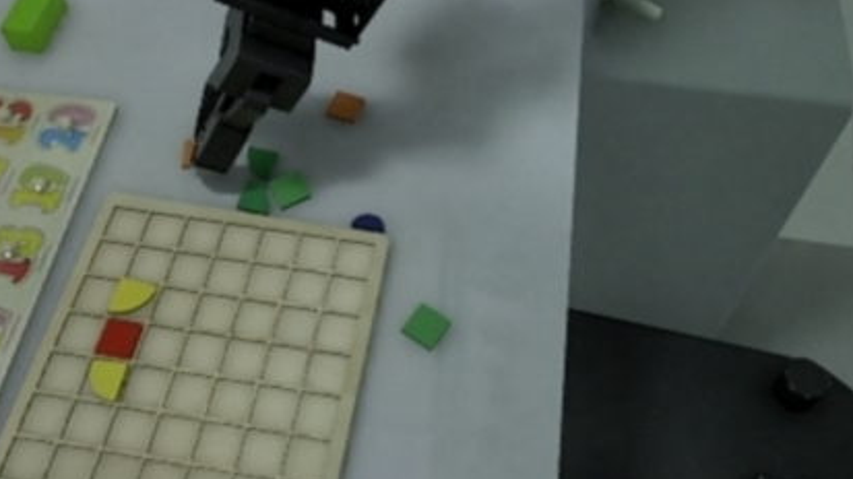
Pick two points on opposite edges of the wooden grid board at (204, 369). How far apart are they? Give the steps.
True span ≈ 22.5 cm
Opposite edges: (42, 342), (357, 395)
Apparent span = √((357 - 42)² + (395 - 342)²) = 319 px
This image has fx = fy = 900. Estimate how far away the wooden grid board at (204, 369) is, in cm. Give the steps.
Depth = focal length × true span / apparent span = 900 × 22.5 / 319 = 63.5 cm
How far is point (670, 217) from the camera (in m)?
1.055
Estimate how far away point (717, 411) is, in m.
1.082
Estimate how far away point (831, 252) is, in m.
1.542
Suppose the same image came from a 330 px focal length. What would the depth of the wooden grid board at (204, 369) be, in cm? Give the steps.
Depth = focal length × true span / apparent span = 330 × 22.5 / 319 = 23.3 cm
